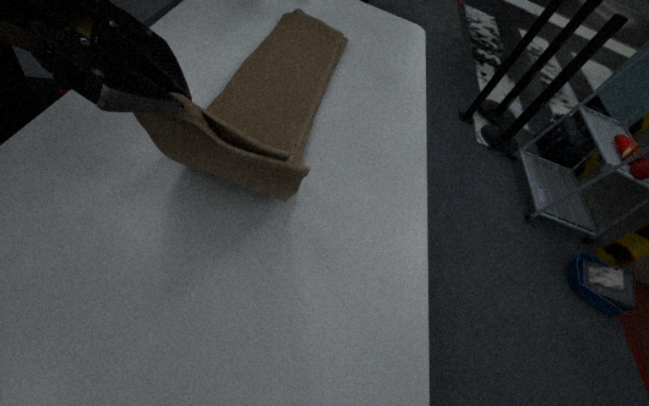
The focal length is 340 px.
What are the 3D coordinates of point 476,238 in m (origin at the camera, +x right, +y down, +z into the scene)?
(0.772, 0.178, 1.742)

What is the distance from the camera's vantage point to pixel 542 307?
1599 mm

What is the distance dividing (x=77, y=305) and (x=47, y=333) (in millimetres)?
33

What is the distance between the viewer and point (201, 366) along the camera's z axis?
13.95 inches

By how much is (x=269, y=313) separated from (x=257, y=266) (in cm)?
6.3

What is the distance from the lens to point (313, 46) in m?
0.799

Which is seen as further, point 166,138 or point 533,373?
point 533,373

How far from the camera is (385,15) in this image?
3.457 ft

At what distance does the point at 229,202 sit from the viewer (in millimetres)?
484

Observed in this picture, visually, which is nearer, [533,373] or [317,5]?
[317,5]

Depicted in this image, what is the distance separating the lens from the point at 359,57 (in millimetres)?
848

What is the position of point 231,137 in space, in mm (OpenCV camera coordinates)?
(-79, -56, 293)

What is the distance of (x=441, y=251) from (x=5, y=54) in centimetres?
165.8

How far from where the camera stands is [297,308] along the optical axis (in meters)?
0.421

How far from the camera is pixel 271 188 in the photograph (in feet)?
1.279

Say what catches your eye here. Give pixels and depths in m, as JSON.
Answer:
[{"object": "long brown strip", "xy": [265, 142], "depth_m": 0.545}, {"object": "rack", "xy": [614, 167], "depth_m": 1.583}]

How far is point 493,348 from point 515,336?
0.141m

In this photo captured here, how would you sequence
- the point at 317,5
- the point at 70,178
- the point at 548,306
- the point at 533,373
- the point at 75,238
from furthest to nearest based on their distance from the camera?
the point at 548,306, the point at 533,373, the point at 317,5, the point at 70,178, the point at 75,238
